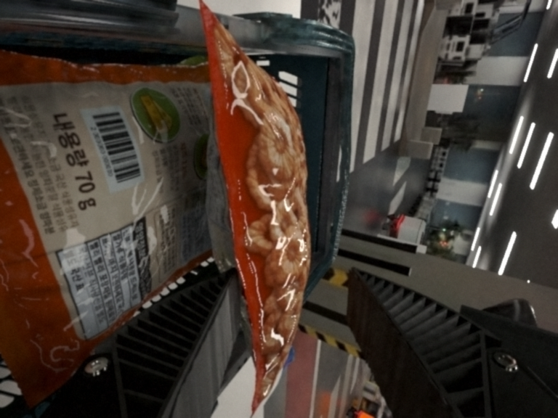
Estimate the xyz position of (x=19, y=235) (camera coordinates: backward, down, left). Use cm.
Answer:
(-13.5, 1.2, 11.4)

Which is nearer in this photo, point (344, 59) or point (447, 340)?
point (447, 340)

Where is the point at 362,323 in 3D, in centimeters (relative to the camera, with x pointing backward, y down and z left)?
(-11.3, 4.2, -3.1)

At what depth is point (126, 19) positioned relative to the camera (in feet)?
0.284

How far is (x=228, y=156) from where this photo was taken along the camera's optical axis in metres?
0.099

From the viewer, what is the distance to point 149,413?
0.064 metres

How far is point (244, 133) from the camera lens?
10.5 centimetres

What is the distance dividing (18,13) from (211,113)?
0.193ft

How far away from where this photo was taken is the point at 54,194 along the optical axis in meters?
0.136

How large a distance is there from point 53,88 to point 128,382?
0.416 ft

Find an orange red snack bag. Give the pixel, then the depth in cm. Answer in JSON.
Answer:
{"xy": [253, 105], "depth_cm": 10.8}

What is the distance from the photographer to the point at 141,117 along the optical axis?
16.0 cm

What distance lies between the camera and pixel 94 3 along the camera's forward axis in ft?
0.243

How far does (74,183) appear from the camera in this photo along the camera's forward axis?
5.46 inches

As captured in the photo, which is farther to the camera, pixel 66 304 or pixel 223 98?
pixel 66 304

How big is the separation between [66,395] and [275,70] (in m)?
0.262

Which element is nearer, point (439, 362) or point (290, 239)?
point (439, 362)

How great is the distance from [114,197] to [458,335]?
153mm
